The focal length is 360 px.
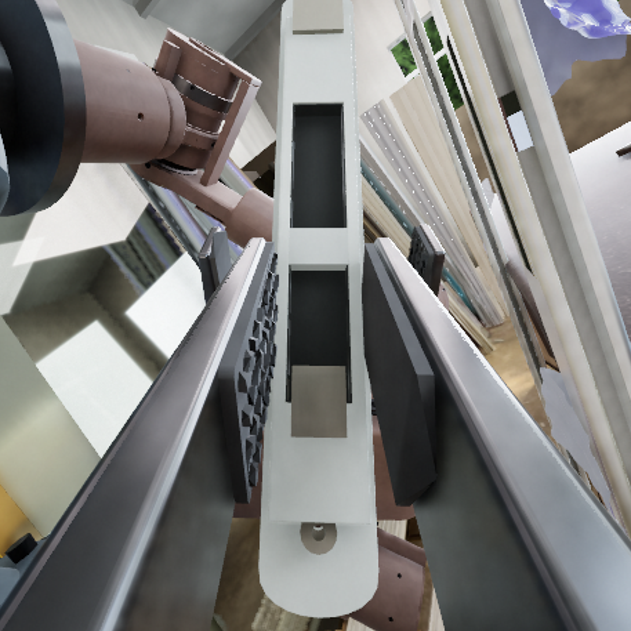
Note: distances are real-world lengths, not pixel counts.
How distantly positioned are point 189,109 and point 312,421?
393 mm

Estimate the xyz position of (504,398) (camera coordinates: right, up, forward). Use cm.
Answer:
(1.9, -0.8, 3.9)

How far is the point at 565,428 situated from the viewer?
28.9cm

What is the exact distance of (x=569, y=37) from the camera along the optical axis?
19.7 cm

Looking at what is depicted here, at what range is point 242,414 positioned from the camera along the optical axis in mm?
48

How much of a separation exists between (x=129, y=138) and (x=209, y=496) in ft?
1.110

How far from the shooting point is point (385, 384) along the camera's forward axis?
2.44 inches

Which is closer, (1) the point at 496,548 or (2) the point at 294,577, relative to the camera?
(1) the point at 496,548

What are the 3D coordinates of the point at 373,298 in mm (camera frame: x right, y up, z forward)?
(11, 4, 73)

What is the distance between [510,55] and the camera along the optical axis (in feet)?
0.615

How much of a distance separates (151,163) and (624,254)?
63.0cm

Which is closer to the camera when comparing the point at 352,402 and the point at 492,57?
the point at 352,402

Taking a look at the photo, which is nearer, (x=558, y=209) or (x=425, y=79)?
(x=558, y=209)

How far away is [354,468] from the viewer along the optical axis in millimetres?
79

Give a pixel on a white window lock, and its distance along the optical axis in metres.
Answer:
(338, 461), 0.079 metres

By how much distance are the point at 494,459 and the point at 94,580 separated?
3.1 cm

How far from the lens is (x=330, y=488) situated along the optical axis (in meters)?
0.078

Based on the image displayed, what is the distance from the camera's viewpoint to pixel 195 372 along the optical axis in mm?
41
